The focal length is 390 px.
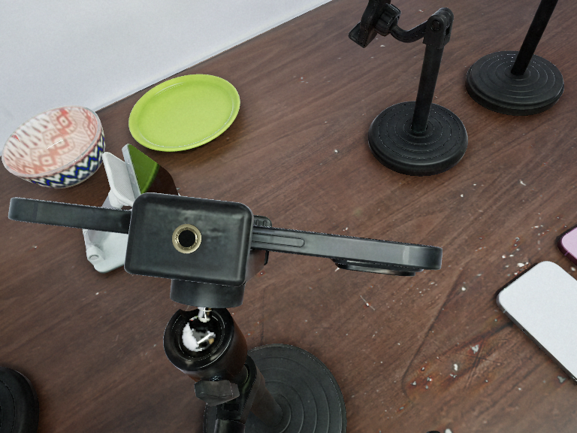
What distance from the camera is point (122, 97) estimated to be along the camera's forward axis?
0.615 meters

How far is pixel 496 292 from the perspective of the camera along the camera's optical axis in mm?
355

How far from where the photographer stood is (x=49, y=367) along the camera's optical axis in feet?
1.184

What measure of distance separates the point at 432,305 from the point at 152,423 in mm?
263

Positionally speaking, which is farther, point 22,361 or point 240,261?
point 22,361

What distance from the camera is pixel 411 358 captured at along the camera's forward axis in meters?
0.331

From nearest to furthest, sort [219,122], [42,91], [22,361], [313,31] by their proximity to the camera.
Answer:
[22,361]
[219,122]
[42,91]
[313,31]

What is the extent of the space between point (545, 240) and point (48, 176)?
1.711 ft

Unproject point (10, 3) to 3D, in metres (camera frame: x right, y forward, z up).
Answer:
(-0.335, 0.469, 0.257)

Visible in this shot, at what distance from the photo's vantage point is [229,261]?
112 millimetres

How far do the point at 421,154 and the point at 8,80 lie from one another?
542 millimetres

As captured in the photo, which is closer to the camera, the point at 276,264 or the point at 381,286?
the point at 381,286

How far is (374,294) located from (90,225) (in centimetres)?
29.2

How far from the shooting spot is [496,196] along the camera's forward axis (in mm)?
414

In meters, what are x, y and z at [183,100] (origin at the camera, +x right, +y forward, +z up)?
(-0.149, 0.552, 0.165)

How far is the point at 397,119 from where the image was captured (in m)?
0.466

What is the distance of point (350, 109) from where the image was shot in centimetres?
51.5
